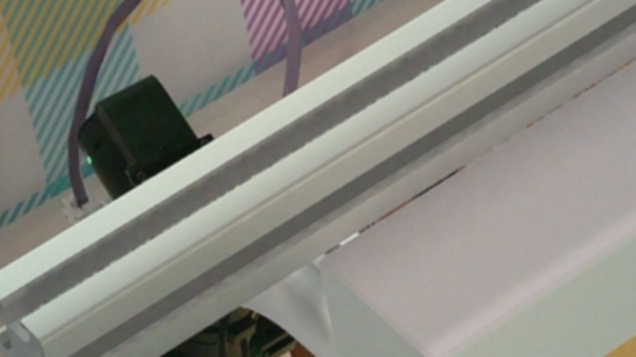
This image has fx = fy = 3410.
Question: Can you see whether the surface at (177, 14) or the surface at (548, 18) is farther from the camera?
Answer: the surface at (177, 14)

Question: Can you see whether the surface at (430, 46) or the surface at (393, 16) is farther from the camera?
Answer: the surface at (393, 16)

Question: How far back from the lens is the surface at (368, 54) in cm?
Answer: 91.9 cm

Question: how far away is the surface at (551, 277) from the camera in this shot
(in cm)
Answer: 89.4 cm

Question: Distance of the surface at (129, 321) from the lens in cm?
Answer: 88.9 cm

Question: Next, the distance between the surface at (430, 46) and the surface at (177, 14). (in cm)
Answer: 144.3 cm

Question: Work out how far the surface at (393, 16) is from the surface at (548, 18). (in cm)
Answer: 150.0 cm

Question: Q: distance between the surface at (368, 54) and the surface at (129, 321) in cm?
Answer: 9.9 cm

